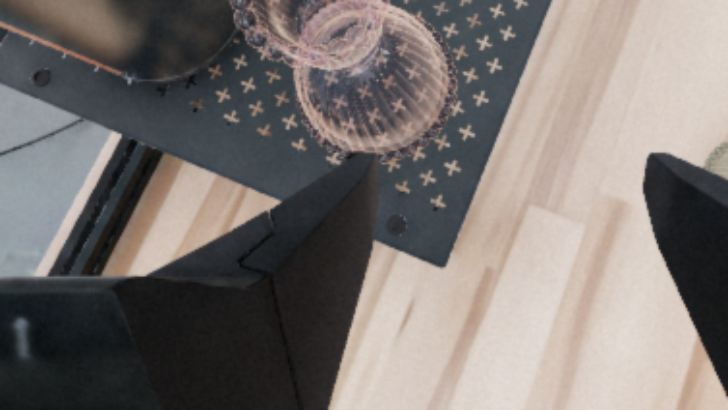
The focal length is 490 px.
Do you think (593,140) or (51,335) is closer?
(51,335)

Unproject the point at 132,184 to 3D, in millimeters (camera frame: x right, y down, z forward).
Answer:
(-144, -19, 372)

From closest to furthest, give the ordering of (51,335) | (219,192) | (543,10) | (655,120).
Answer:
(51,335), (543,10), (655,120), (219,192)

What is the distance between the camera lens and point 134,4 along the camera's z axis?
0.174 m

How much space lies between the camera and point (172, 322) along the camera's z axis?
5.1 cm

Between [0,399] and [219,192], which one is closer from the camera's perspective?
[0,399]

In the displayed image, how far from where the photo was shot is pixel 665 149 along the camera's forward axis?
302 mm

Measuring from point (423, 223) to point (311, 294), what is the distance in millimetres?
129

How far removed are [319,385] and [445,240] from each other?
0.123 meters

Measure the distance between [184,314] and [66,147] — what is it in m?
1.472

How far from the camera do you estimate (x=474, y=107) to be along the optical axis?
0.200m

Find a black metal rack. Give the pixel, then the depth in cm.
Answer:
(410, 236), 20.5 cm

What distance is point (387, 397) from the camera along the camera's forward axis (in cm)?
34.4

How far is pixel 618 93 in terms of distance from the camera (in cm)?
31.0

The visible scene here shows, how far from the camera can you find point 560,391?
0.318 meters

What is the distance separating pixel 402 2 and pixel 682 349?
0.284m

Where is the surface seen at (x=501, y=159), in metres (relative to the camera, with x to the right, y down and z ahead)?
(0.101, -0.033, 0.329)

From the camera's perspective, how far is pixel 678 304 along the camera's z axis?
30.0cm
